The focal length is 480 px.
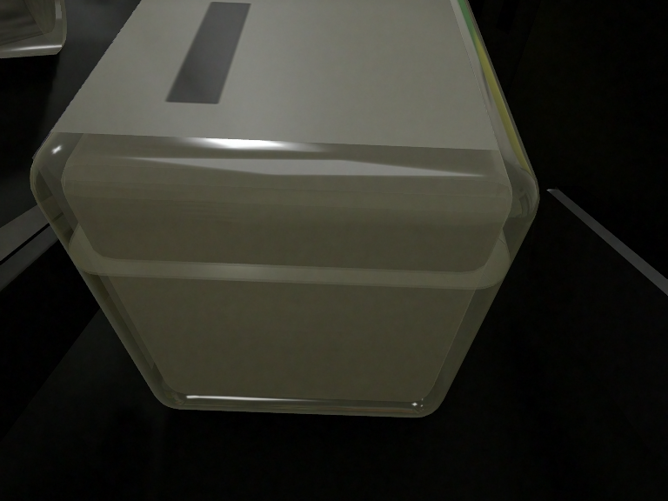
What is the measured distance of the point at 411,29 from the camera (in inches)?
2.38

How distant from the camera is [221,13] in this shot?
0.203ft

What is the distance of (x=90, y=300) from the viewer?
6.8 centimetres

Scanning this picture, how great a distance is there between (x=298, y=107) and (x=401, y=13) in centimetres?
2.6

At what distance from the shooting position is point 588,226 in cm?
6.3

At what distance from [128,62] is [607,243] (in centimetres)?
6.1

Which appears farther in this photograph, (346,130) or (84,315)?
(84,315)

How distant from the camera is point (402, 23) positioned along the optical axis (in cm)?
6.2

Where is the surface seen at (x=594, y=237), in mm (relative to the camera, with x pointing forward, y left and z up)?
(62, -34, 2)

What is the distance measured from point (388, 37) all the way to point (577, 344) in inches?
1.89

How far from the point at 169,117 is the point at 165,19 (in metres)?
0.022

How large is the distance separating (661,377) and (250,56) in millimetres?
56

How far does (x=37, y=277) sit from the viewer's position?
0.055m

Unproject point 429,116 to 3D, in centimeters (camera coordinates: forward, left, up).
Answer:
(4.8, -1.0, 1.4)

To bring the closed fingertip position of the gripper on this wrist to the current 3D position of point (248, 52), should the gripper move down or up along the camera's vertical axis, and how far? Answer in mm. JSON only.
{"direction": "up", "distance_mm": 19}

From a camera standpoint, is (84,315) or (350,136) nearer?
(350,136)

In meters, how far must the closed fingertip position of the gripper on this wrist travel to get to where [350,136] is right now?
0.036

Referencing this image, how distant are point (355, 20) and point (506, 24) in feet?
0.226

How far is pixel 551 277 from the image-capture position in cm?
7.3

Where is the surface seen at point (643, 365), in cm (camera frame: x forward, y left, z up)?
(5.2, -3.4, -1.3)

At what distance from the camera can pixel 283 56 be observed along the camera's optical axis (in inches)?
2.16

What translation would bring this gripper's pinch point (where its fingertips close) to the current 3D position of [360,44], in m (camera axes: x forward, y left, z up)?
(-0.023, -0.004, 0.021)

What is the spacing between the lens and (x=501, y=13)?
11.3 centimetres

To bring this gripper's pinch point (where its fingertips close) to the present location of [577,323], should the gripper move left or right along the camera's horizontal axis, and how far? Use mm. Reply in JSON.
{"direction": "right", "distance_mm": 34}
